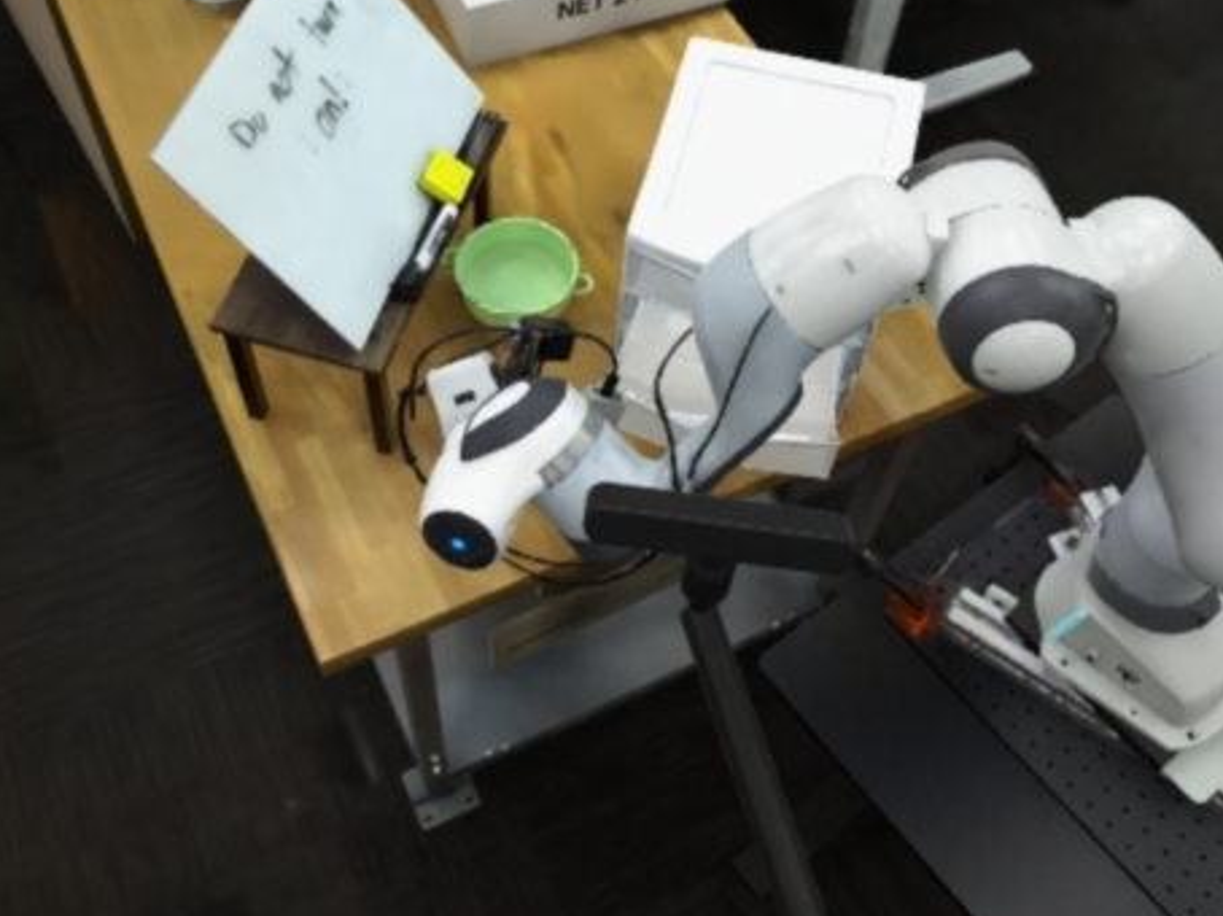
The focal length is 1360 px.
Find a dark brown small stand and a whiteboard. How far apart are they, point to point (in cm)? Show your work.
Dark brown small stand: pixel (273, 303), depth ≈ 147.9 cm
Whiteboard: pixel (324, 198), depth ≈ 142.8 cm
Difference in the image plane ≈ 12.6 cm
Depth difference = 147.9 − 142.8 = 5.1 cm
Distance = √(difference in the image plane² + depth difference²) = √(12.6² + 5.1²) = 13.6 cm
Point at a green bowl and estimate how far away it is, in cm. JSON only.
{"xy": [505, 257], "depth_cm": 176.7}
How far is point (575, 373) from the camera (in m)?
1.67
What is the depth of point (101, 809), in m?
2.07
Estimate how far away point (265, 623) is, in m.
2.25
